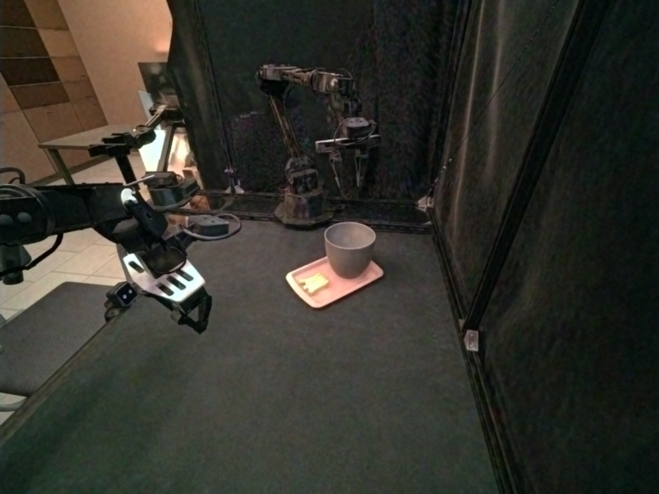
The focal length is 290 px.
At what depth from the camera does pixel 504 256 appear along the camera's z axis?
448 mm

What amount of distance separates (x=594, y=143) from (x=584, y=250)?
4.33 inches

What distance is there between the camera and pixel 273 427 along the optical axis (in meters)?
0.45

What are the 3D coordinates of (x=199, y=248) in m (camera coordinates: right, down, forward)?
(-0.383, 0.005, 0.859)

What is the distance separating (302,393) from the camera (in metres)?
0.49

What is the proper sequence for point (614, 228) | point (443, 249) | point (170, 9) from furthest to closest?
point (170, 9)
point (443, 249)
point (614, 228)

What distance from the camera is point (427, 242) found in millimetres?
870

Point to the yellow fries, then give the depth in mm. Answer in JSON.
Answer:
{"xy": [322, 282], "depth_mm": 702}

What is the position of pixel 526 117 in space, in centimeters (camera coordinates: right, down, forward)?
(30.4, -20.0, 45.0)

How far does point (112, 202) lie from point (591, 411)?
528 millimetres

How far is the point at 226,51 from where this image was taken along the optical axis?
0.93m

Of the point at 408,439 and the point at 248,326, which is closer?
the point at 408,439

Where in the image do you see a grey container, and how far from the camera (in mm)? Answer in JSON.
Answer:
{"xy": [358, 252], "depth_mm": 658}

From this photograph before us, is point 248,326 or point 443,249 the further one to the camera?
point 443,249

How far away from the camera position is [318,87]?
2.334 feet

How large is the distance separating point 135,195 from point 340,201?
825 millimetres

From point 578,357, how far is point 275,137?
1.07 metres

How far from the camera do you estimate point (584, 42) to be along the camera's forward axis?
0.990ft

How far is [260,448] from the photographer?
1.390ft
